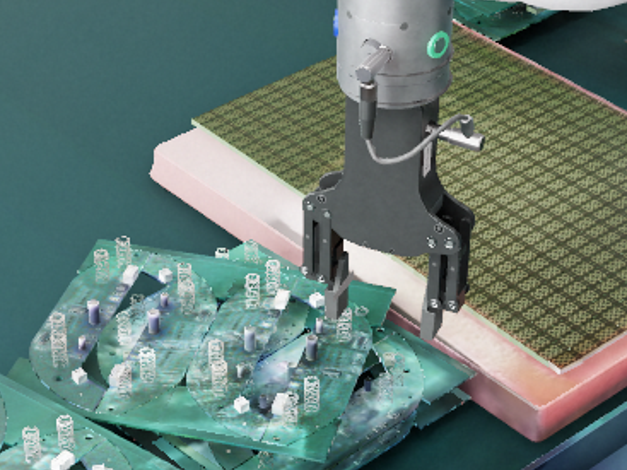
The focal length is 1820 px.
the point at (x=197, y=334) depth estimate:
107.5 centimetres
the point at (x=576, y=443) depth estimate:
101.9 centimetres
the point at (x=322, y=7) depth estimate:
149.4 centimetres
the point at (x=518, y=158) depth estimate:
126.0 centimetres
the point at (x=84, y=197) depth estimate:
127.5 centimetres
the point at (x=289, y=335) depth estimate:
110.7 centimetres
